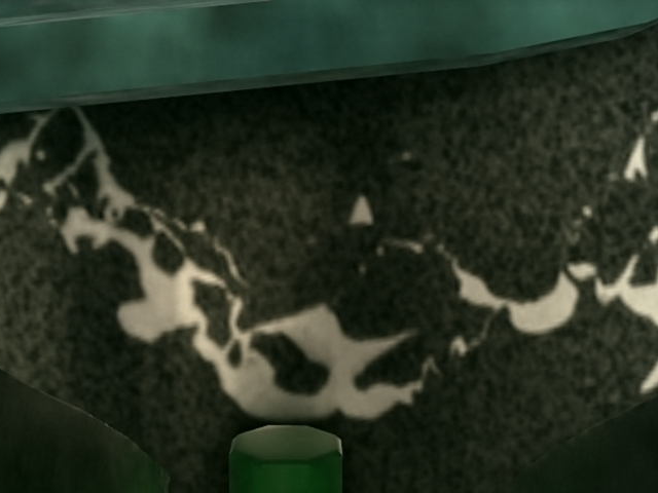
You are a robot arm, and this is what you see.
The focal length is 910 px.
range to the spot at (557, 164) = 127 millimetres.
dist the spot at (495, 154) to the spot at (557, 164) = 9 millimetres.
the spot at (616, 408) or the spot at (406, 0) farther away = The spot at (616, 408).
depth reading for the spot at (44, 482) = 60 millimetres.
est. distance the spot at (87, 117) to the spot at (406, 0) = 57 millimetres.
camera range to the spot at (87, 117) = 125 millimetres.
